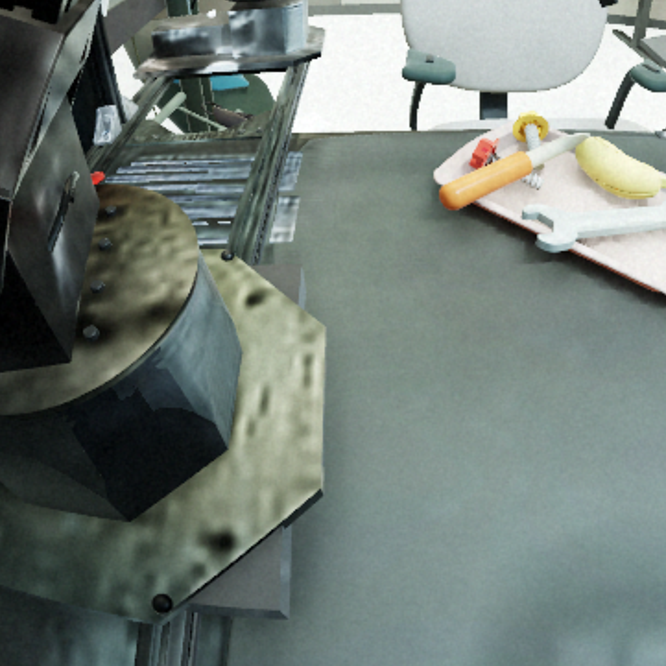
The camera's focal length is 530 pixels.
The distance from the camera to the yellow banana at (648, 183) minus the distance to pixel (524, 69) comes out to -23.9 inches.
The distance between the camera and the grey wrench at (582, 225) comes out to 12.8 inches.
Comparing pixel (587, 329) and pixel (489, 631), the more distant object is pixel (587, 329).
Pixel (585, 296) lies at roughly 12.2 inches from the camera.
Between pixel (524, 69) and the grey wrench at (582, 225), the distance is 32.0 inches.
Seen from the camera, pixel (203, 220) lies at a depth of 15.4 inches.
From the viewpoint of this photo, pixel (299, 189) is 16.1 inches away.
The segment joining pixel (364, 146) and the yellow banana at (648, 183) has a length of 9.7 inches.
